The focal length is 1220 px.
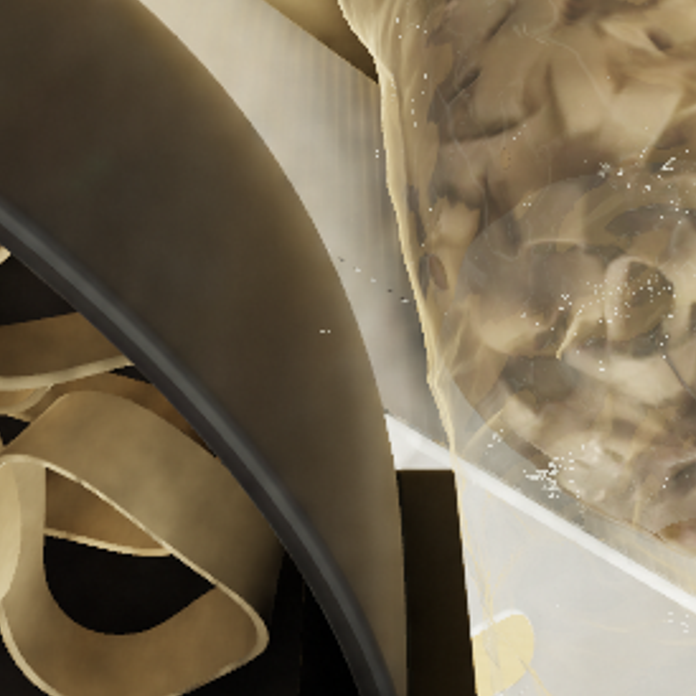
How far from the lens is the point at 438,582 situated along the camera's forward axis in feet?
0.378

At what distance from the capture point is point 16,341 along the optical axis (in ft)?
0.421

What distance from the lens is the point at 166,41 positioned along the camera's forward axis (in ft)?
0.364

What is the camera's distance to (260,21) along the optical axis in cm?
37.2

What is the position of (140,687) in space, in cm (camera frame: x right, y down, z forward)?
(-2.9, 4.6, 17.9)

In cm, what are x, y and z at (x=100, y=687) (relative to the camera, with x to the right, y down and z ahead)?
(-3.5, 4.7, 18.0)

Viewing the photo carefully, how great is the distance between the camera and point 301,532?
3.51 inches

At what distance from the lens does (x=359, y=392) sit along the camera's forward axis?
0.112m

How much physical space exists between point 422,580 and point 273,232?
0.035 m

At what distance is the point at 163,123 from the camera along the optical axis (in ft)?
0.317

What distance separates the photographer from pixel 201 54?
33.3 centimetres

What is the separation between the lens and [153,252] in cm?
8.5

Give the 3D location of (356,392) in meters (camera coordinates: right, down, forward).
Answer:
(0.001, 0.004, 0.111)

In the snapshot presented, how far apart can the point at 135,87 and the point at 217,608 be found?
9.9 cm
